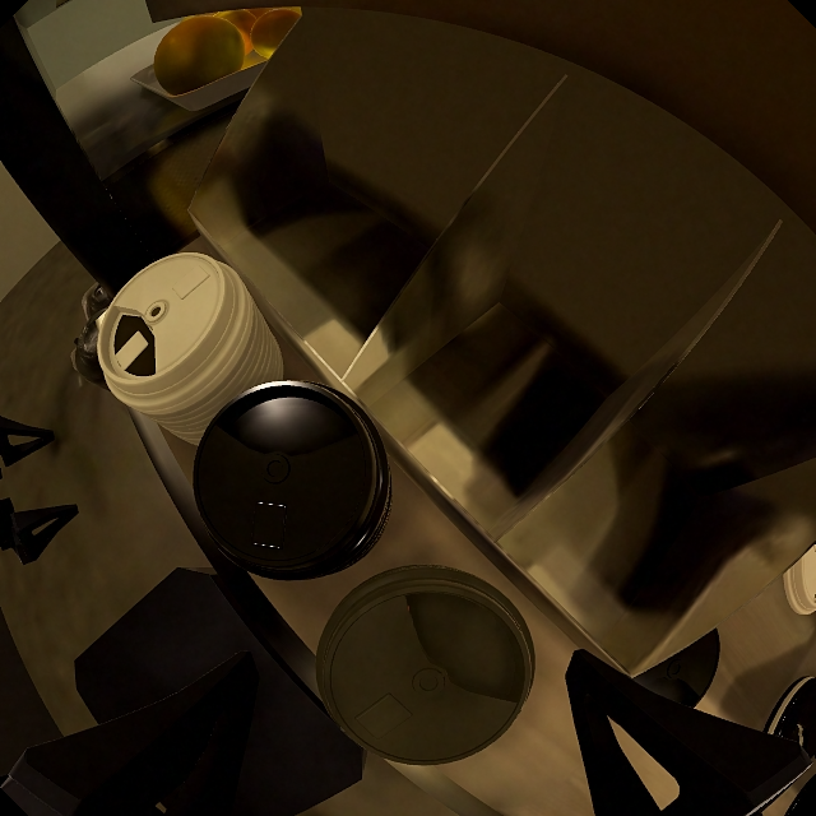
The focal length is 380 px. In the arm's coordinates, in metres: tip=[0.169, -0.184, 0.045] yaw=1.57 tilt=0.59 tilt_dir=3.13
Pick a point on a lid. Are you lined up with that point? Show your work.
Lid: pixel (233, 384)
Going straight down, the gripper lands at: (411, 650)
Error right in the picture ≈ -0.089 m
Error up in the picture ≈ 0.117 m
Picture right, in the arm's axes = (cos(yaw), sin(yaw)) = (cos(1.57), sin(1.57)) = (0.001, 1.000)
Picture up, in the arm's axes = (-sin(yaw), cos(yaw)) = (-1.000, 0.001)
Move = error right × picture right + error up × picture up = -0.089 × (0.001, 1.000) + 0.117 × (-1.000, 0.001) = (-0.117, -0.089) m
Goal = tip + move = (0.169, -0.184) + (-0.117, -0.089) = (0.052, -0.273) m
Length of the move = √((-0.117)² + (-0.089)²) = 0.147 m
Lined up (within 0.02 m)? 0.147 ≥ 0.02, so no
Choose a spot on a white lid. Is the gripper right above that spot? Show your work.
White lid: pixel (181, 314)
Going straight down, the gripper lands at: (411, 650)
Error right in the picture ≈ -0.110 m
Error up in the picture ≈ 0.140 m
Picture right, in the arm's axes = (cos(yaw), sin(yaw)) = (cos(1.57), sin(1.57)) = (0.001, 1.000)
Picture up, in the arm's axes = (-sin(yaw), cos(yaw)) = (-1.000, 0.001)
Move = error right × picture right + error up × picture up = -0.110 × (0.001, 1.000) + 0.140 × (-1.000, 0.001) = (-0.140, -0.110) m
Goal = tip + move = (0.169, -0.184) + (-0.140, -0.110) = (0.029, -0.294) m
Length of the move = √((-0.140)² + (-0.110)²) = 0.178 m
Lined up (within 0.02 m)? 0.178 ≥ 0.02, so no
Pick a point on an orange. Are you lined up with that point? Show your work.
Orange: pixel (190, 69)
Going straight down, the gripper lands at: (411, 650)
Error right in the picture ≈ -0.172 m
Error up in the picture ≈ 0.356 m
Picture right, in the arm's axes = (cos(yaw), sin(yaw)) = (cos(1.57), sin(1.57)) = (0.001, 1.000)
Picture up, in the arm's axes = (-sin(yaw), cos(yaw)) = (-1.000, 0.001)
Move = error right × picture right + error up × picture up = -0.172 × (0.001, 1.000) + 0.356 × (-1.000, 0.001) = (-0.356, -0.172) m
Goal = tip + move = (0.169, -0.184) + (-0.356, -0.172) = (-0.187, -0.356) m
Length of the move = √((-0.356)² + (-0.172)²) = 0.395 m
Lined up (within 0.02 m)? 0.395 ≥ 0.02, so no
